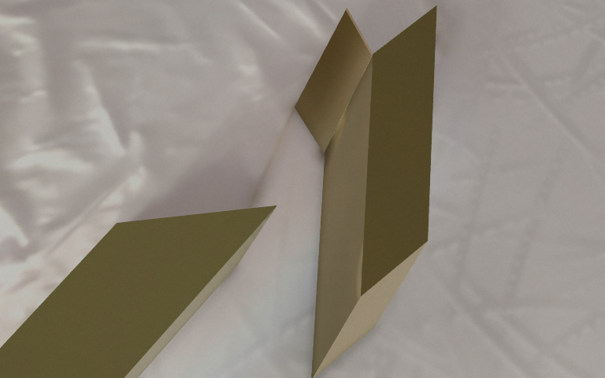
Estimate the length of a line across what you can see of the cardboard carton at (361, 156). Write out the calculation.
Real span: about 30.3 cm
Edge pixels: (354, 343), (366, 42)
Span in the image = sqrt((366 - 354)^2 + (343 - 42)^2) = 301 px
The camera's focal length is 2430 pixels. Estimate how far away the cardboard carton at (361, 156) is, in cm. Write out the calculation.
Distance = focal length * real span / span in the image = 2430 * 30.3 / 301 = 244.6 cm
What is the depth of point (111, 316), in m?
2.253
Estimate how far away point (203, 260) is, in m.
2.303
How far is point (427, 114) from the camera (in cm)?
236.8
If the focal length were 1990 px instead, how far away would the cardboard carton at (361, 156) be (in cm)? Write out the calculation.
Distance = focal length * real span / span in the image = 1990 * 30.3 / 301 = 200.3 cm
